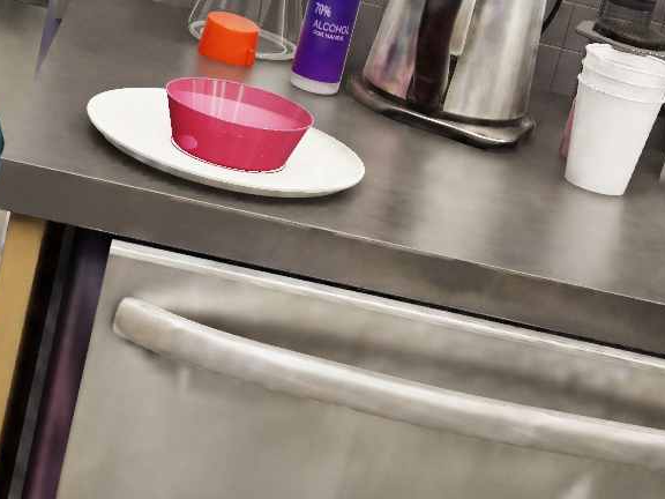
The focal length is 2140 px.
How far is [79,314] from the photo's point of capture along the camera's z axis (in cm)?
168.7

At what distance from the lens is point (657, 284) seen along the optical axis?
166.6 cm

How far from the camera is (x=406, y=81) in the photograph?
6.328ft

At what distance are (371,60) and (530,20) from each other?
153mm

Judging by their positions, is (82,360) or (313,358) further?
(82,360)

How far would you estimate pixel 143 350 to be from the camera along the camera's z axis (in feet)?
5.300

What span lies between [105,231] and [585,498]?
427 mm

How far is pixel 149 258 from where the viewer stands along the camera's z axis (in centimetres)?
159.0

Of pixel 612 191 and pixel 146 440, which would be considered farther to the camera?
pixel 612 191

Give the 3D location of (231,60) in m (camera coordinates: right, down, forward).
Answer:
(-0.094, -0.175, 1.988)

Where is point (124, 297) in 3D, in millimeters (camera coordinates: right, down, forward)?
(-156, 36, 1600)

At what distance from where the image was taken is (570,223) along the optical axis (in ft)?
5.798

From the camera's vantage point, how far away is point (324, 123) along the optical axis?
1878 mm

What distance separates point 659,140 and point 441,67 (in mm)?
335

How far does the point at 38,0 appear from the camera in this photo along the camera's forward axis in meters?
2.238

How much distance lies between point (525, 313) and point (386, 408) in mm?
139

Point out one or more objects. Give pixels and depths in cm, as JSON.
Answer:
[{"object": "purple pump bottle", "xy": [316, 54], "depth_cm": 194.8}, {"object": "stacked white cups", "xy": [600, 135], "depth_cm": 184.9}, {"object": "pink bowl", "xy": [210, 112], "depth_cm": 174.3}, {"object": "white plate", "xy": [128, 118], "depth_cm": 172.4}]

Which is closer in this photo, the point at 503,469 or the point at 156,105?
the point at 503,469
